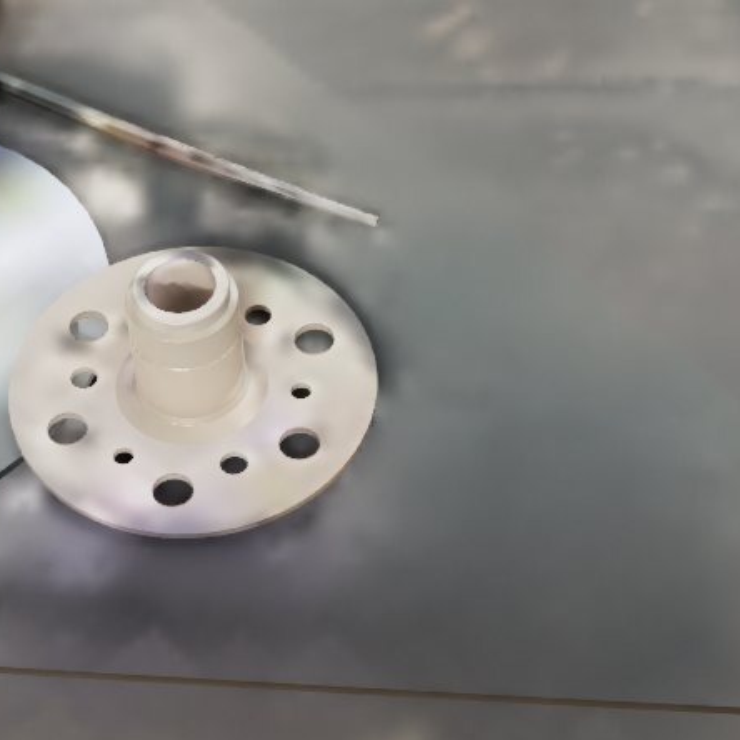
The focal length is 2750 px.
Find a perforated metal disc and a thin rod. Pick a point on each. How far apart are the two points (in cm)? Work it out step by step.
Perforated metal disc: at (174, 405), depth ≈ 73.5 cm
Thin rod: at (134, 137), depth ≈ 81.3 cm
Gap across the image ≈ 8.0 cm
Depth gap = 81.3 − 73.5 = 7.8 cm
Distance = √(gap across the image² + depth gap²) = √(8.0² + 7.8²) = 11.2 cm
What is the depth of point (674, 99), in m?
0.801
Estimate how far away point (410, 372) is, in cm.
75.0
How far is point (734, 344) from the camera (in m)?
0.741
